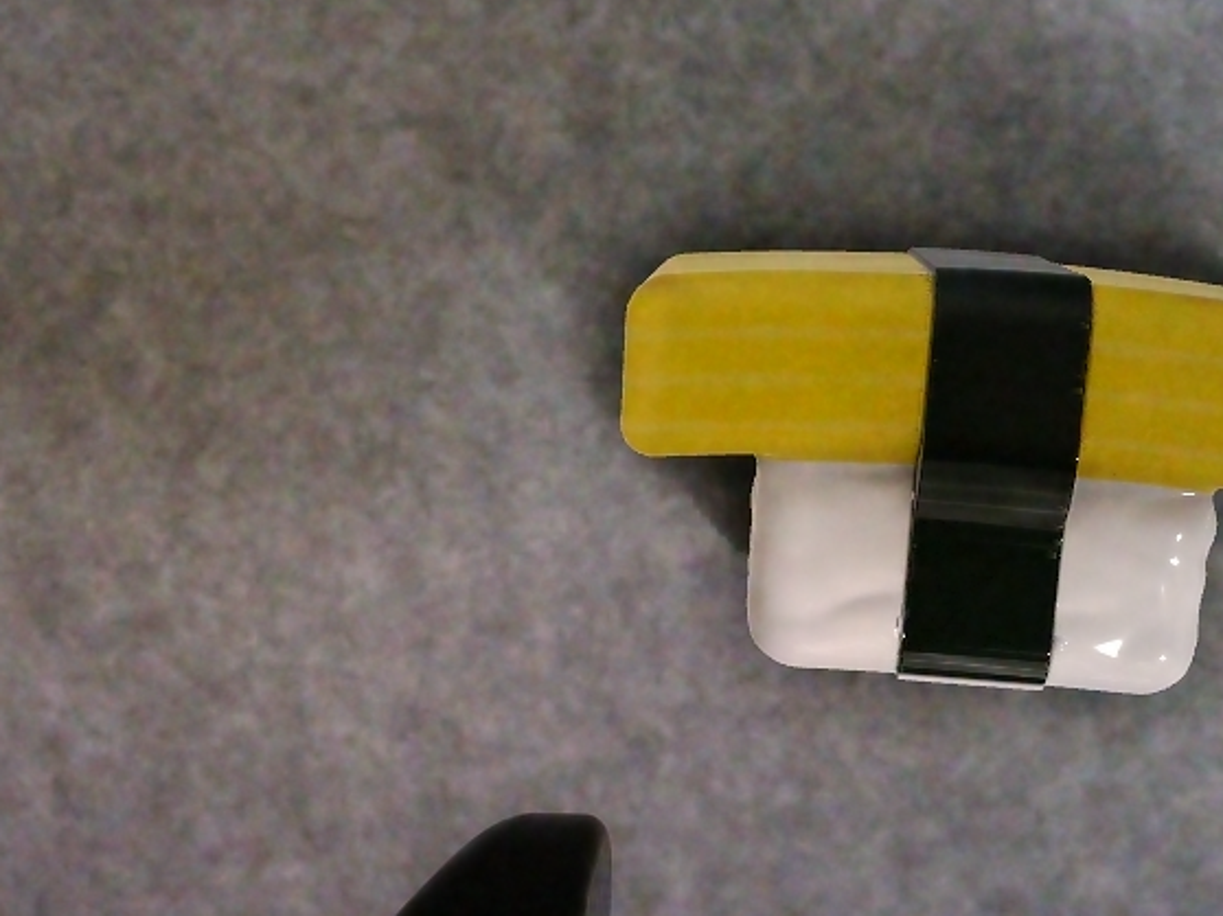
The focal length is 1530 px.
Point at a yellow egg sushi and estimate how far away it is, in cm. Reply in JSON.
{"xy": [993, 470], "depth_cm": 8.3}
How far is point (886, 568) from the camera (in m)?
0.09
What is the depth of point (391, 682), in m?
0.11
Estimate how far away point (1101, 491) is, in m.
0.09
